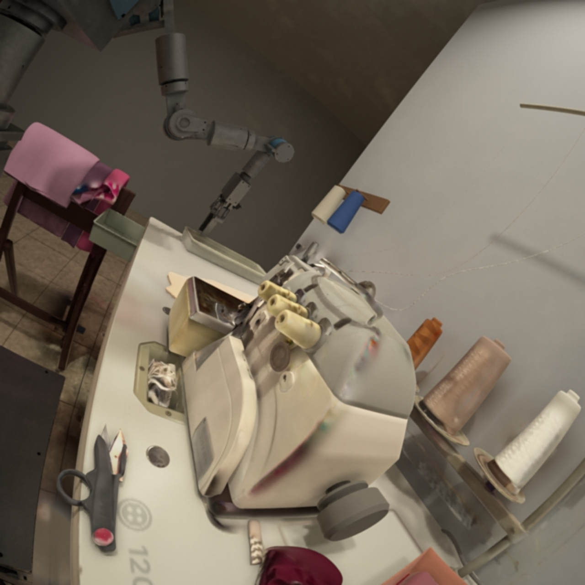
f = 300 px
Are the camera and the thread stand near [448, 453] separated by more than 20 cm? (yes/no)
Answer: Yes.
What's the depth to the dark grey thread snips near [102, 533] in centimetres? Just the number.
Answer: 13.0
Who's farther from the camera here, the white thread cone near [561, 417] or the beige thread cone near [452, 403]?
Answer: beige thread cone
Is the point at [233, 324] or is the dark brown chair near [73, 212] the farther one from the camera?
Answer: dark brown chair near [73, 212]
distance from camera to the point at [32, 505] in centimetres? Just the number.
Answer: 32.9
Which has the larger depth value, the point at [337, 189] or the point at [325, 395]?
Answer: point at [337, 189]
